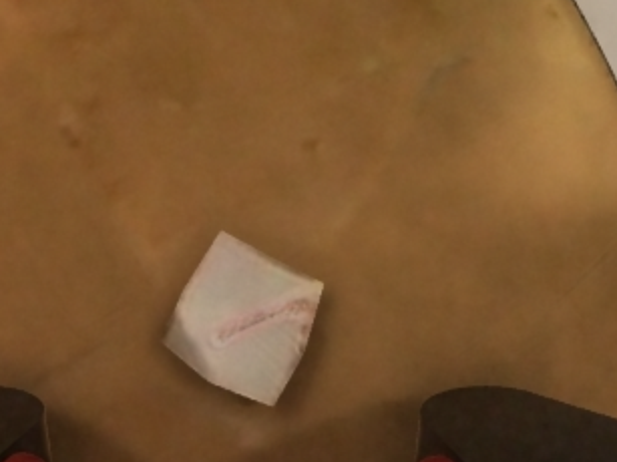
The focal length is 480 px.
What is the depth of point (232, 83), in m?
0.088
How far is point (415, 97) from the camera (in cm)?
8.8
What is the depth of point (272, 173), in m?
0.087
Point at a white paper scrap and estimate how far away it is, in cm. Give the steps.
Position in the image: (220, 310)
Opposite edges: (211, 383), (276, 259)
Apparent size = √((276 − 211)² + (383 − 259)²) = 140 px
True size ≈ 2.5 cm
Depth = focal length × true size ÷ apparent size = 480 × 2.5 ÷ 140 = 8.6 cm
